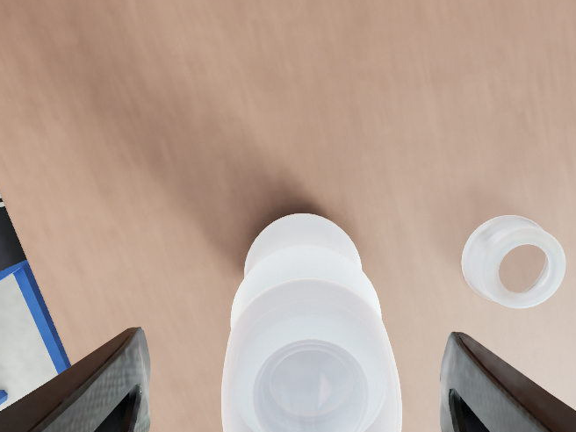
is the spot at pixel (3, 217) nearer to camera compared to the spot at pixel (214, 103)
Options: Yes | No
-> No
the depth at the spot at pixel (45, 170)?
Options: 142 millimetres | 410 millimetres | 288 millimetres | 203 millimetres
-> 203 millimetres
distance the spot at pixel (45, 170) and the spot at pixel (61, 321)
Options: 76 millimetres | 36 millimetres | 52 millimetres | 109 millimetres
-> 76 millimetres
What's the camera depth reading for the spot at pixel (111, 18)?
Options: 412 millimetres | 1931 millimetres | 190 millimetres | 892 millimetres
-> 190 millimetres
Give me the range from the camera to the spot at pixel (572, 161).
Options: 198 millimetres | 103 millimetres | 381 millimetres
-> 198 millimetres
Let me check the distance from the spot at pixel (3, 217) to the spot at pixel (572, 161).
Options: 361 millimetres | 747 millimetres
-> 361 millimetres
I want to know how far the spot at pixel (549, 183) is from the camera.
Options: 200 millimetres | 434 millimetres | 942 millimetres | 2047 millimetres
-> 200 millimetres
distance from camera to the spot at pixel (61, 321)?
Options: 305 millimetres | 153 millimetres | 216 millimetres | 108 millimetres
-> 216 millimetres
